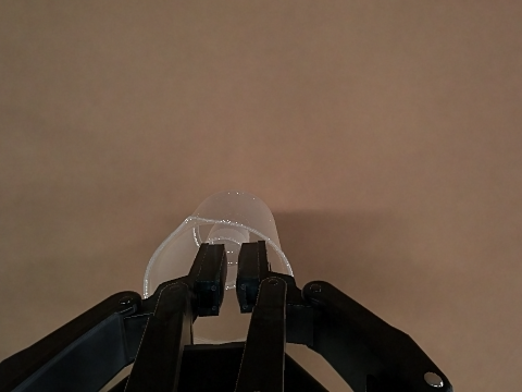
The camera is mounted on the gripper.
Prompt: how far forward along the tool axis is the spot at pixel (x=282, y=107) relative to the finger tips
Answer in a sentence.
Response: Looking down the gripper's axis, the fingertips are behind the spot at pixel (x=282, y=107) by 0.057 m.

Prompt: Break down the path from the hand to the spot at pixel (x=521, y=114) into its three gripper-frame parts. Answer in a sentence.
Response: Measured from the fingertips in the gripper frame, the spot at pixel (x=521, y=114) lies 0.238 m right, 0.095 m up and 0.057 m forward.

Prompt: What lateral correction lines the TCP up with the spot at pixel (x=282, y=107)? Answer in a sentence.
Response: Measured left/right from the fingertips, the spot at pixel (x=282, y=107) sits 0.037 m right.

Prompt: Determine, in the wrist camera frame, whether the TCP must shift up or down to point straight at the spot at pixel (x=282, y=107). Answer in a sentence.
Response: In image space, the end effector points at the spot at pixel (x=282, y=107) after moving up.

